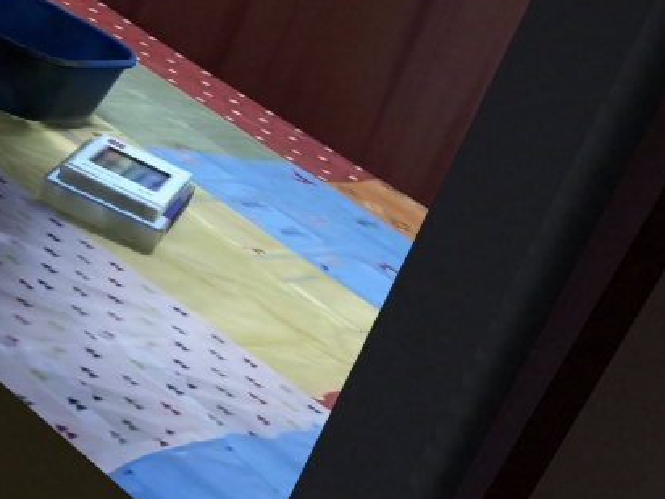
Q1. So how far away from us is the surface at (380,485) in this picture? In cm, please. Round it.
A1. 59

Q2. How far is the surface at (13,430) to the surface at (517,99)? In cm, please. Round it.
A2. 46

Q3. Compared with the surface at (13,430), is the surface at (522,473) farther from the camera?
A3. No

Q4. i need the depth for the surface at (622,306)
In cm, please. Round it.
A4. 58

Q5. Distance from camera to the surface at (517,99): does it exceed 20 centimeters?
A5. Yes

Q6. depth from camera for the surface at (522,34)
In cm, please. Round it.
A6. 56

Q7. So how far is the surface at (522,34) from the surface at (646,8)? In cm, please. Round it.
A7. 4

